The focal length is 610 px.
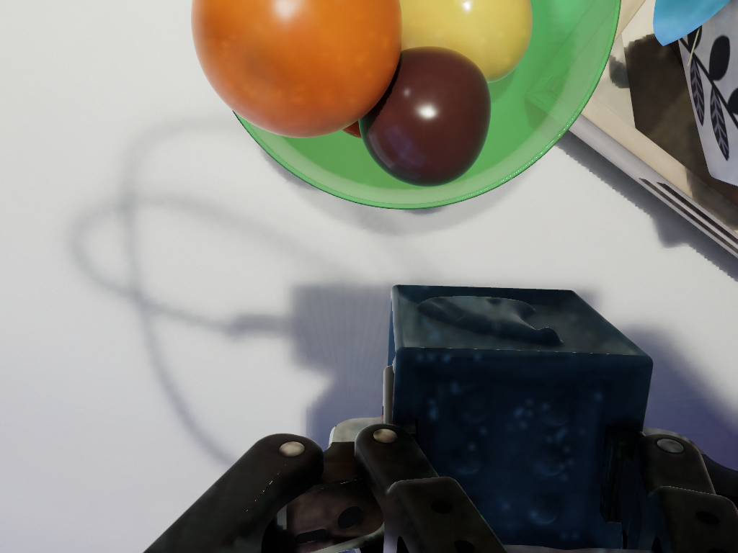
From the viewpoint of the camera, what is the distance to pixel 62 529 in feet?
1.229

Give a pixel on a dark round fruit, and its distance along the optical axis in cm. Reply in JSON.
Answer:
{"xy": [447, 140], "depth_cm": 22.4}

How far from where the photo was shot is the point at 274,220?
325 mm

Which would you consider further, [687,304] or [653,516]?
[687,304]

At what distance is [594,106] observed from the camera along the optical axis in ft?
0.846

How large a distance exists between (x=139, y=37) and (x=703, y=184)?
10.73 inches

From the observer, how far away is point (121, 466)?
1.191 ft

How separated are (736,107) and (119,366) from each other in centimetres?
32.0

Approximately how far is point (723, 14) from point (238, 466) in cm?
20.4

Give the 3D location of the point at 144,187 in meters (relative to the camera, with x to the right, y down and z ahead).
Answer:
(-0.118, -0.047, 0.321)

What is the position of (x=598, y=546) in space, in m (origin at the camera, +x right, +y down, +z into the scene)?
(0.054, 0.063, 0.143)

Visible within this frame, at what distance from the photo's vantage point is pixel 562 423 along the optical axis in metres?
0.135

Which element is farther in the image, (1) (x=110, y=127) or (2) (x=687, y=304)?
(2) (x=687, y=304)

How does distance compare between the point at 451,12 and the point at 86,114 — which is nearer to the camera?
the point at 451,12

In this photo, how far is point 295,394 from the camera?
13.79 inches

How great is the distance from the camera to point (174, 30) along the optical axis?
0.301 m

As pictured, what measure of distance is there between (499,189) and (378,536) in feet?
0.753

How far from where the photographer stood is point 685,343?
1.117ft
